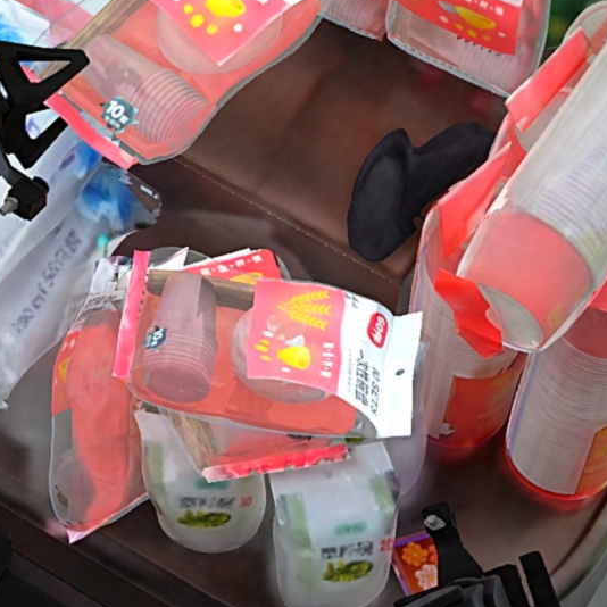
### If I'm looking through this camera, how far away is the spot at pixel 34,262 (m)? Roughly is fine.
Its depth is about 2.4 meters.

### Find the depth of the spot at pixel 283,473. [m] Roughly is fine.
It's about 2.4 meters away.

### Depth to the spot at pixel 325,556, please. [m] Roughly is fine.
Approximately 2.4 meters.

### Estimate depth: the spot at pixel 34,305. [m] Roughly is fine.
It's roughly 2.4 meters from the lens.

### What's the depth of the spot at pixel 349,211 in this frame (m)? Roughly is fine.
About 2.4 meters from the camera.

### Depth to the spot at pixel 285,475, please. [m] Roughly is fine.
About 2.4 meters from the camera.

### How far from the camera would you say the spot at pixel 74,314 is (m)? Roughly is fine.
I'd estimate 2.4 meters.

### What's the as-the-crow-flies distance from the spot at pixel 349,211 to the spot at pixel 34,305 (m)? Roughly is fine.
Around 0.3 meters.

